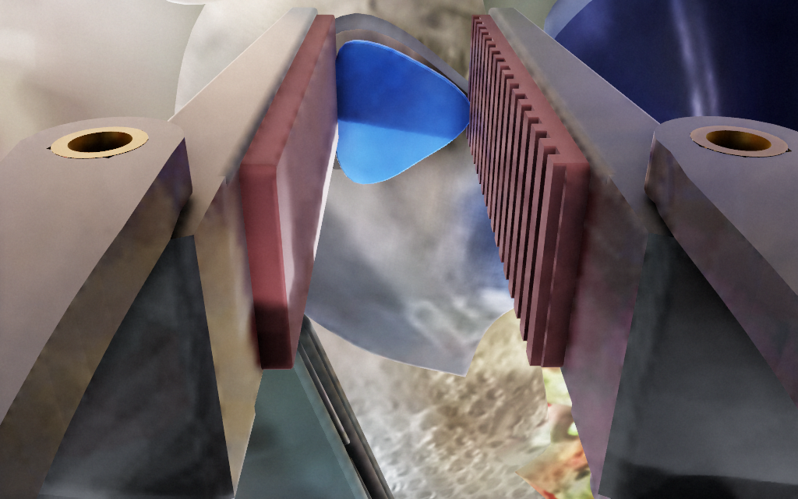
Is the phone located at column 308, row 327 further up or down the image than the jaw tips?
Down.
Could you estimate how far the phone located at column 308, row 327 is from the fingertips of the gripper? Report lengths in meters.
Roughly 0.064 m.
